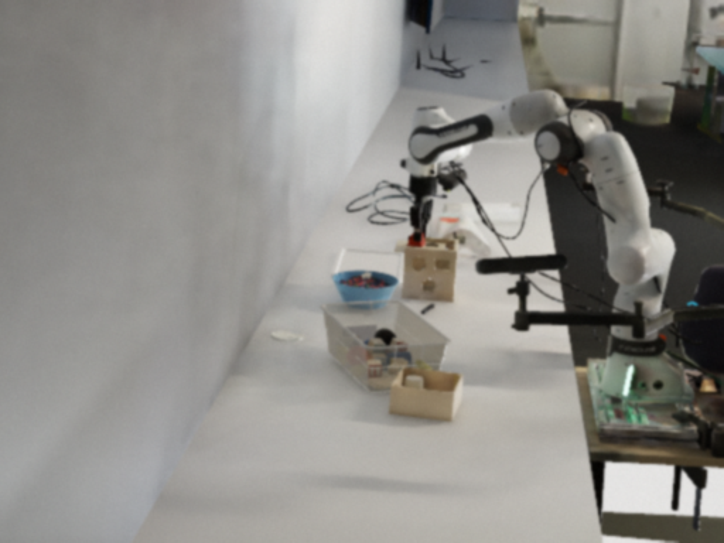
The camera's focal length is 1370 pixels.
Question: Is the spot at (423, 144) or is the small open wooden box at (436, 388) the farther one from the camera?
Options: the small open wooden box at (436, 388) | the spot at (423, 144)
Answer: the spot at (423, 144)

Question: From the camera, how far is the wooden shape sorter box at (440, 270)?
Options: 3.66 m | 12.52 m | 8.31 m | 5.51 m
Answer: 3.66 m

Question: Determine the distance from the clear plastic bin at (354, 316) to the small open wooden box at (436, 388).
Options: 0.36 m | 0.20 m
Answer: 0.36 m

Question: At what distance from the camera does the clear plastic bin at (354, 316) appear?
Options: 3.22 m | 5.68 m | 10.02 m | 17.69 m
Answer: 3.22 m

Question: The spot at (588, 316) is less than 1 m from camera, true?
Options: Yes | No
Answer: No

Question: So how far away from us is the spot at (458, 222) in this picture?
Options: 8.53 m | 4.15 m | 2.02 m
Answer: 4.15 m

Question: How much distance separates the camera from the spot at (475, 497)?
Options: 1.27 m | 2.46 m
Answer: 2.46 m

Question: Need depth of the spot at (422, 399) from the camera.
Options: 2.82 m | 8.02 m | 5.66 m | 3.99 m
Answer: 2.82 m

